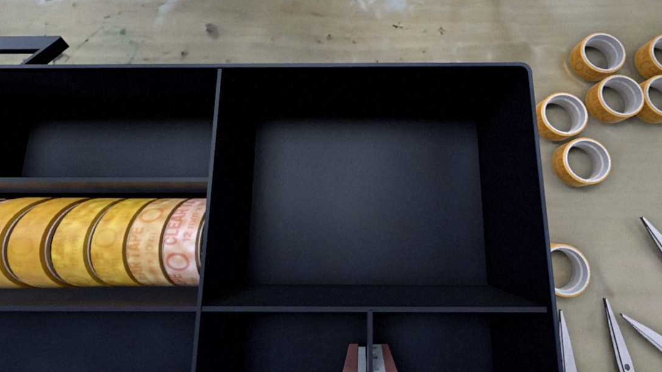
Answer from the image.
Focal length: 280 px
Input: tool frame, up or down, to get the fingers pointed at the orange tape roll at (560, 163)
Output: up
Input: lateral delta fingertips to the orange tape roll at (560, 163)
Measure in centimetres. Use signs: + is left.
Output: -14.3
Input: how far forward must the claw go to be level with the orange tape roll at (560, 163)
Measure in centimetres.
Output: 7.6
